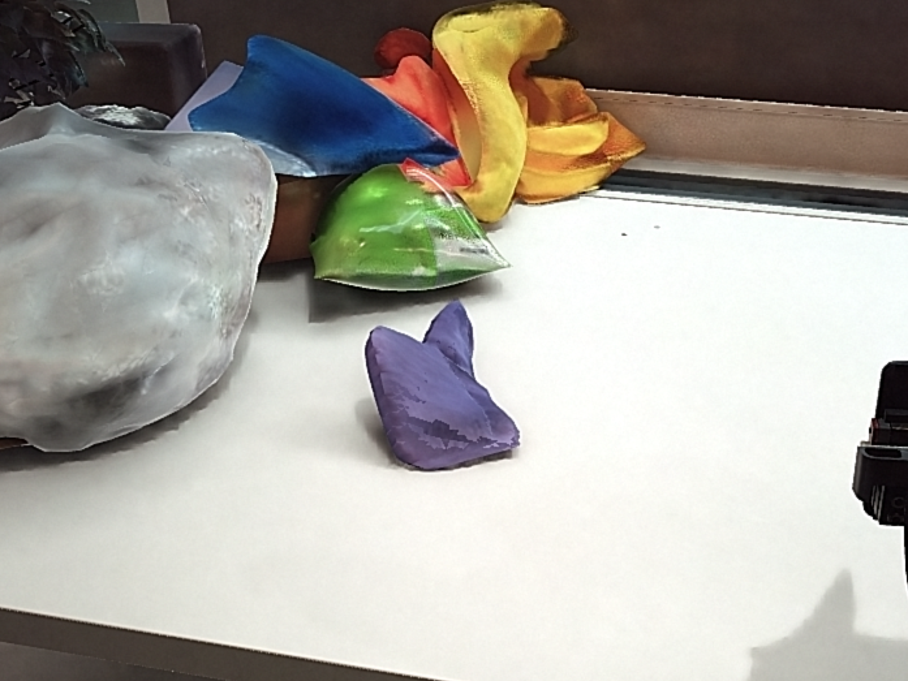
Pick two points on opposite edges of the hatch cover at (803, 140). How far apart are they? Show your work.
Actual size ~ 6.6 cm
Opposite edges: (800, 184), (806, 105)
Apparent size = sqrt((806 - 800)**2 + (184 - 105)**2) = 79 px
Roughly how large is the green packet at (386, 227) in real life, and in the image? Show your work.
Actual size ~ 11.8 cm
Opposite edges: (315, 227), (480, 227)
Apparent size = 480 - 315 = 165 px
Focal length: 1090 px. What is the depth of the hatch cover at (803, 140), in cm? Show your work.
Depth = focal length * actual size / apparent size = 1090 * 6.6 / 79 = 91.1 cm
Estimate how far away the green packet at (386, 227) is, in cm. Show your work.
Depth = focal length * actual size / apparent size = 1090 * 11.8 / 165 = 78.0 cm
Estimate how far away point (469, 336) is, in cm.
67.8
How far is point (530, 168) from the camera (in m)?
0.894
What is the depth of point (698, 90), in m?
0.975
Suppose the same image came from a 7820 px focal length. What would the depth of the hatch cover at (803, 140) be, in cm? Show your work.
Depth = focal length * actual size / apparent size = 7820 * 6.6 / 79 = 653.3 cm
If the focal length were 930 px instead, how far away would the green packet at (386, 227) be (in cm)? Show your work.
Depth = focal length * actual size / apparent size = 930 * 11.8 / 165 = 66.5 cm
